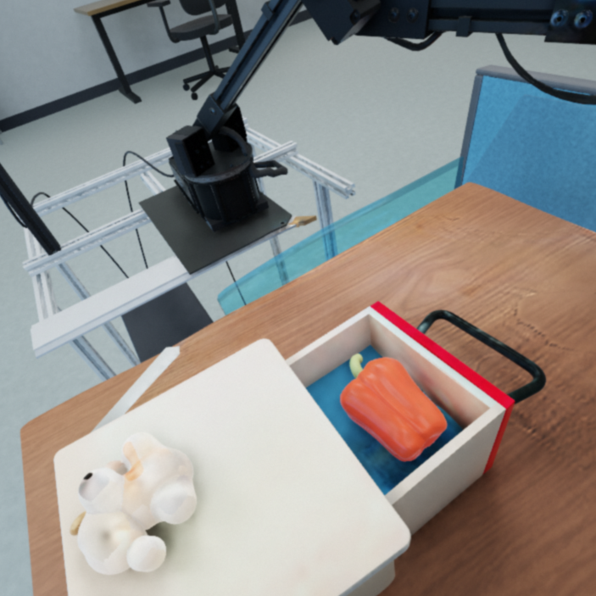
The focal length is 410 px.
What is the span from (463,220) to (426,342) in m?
0.282

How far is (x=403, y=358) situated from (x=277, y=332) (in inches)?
6.42

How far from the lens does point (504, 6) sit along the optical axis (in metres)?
0.270

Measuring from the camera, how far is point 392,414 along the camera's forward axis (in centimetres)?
23.6

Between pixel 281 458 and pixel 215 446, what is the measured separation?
3.9 centimetres

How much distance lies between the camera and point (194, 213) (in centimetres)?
62.6

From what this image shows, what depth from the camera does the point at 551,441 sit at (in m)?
0.294

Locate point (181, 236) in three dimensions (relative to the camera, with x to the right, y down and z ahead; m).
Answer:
(-0.167, -0.086, 0.583)

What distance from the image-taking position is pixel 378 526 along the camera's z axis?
0.595 ft

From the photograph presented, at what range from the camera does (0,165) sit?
1.785 ft

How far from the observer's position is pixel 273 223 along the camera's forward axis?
1.850 feet

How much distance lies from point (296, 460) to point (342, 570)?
0.054 meters

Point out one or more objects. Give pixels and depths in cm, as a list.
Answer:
- bell pepper [398, 409]: 23.6 cm
- drawer [439, 486]: 23.7 cm

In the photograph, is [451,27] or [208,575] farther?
[451,27]

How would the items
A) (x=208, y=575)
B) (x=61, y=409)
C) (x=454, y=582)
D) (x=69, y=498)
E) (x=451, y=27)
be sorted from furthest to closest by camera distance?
1. (x=61, y=409)
2. (x=451, y=27)
3. (x=454, y=582)
4. (x=69, y=498)
5. (x=208, y=575)

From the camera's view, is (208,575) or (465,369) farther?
(465,369)

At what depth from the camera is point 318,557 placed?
0.578 ft

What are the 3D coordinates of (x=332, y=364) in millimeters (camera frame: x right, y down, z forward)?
(26, 50, 306)
